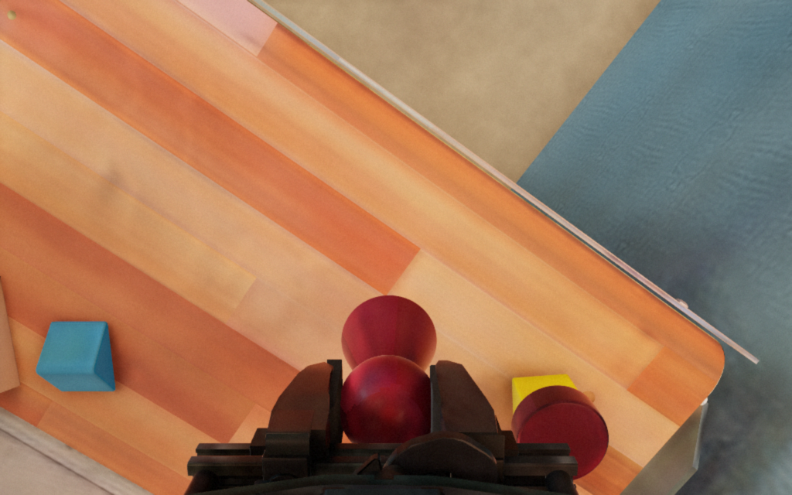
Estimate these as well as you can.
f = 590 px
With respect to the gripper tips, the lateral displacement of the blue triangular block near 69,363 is sixteen centimetres to the left.
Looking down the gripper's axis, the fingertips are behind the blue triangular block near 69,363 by nine centimetres.
